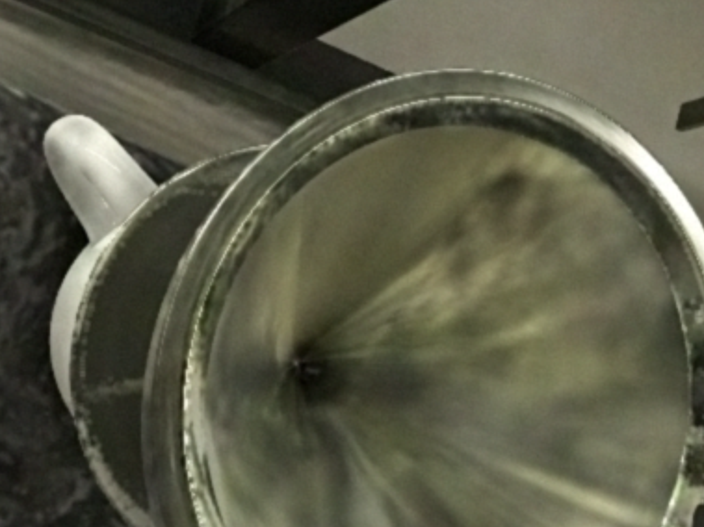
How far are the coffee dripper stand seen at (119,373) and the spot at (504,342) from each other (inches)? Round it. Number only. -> 3
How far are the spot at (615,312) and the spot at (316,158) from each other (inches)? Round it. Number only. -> 3
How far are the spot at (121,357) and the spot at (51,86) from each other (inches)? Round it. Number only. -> 39
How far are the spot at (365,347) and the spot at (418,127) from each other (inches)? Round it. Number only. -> 3
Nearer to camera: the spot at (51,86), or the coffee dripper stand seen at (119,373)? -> coffee dripper stand seen at (119,373)
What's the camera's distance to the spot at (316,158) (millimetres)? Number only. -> 180
